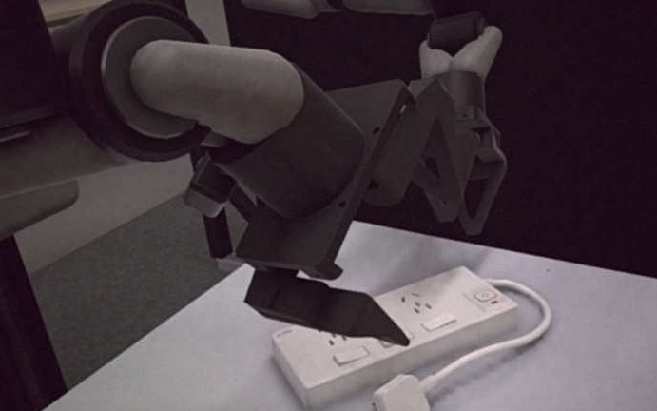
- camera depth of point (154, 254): 217 cm
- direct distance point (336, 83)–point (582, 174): 76 cm
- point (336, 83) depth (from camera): 194 cm
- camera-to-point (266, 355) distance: 59 cm
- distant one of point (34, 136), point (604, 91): Point (604, 91)
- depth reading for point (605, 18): 148 cm
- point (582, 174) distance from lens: 168 cm
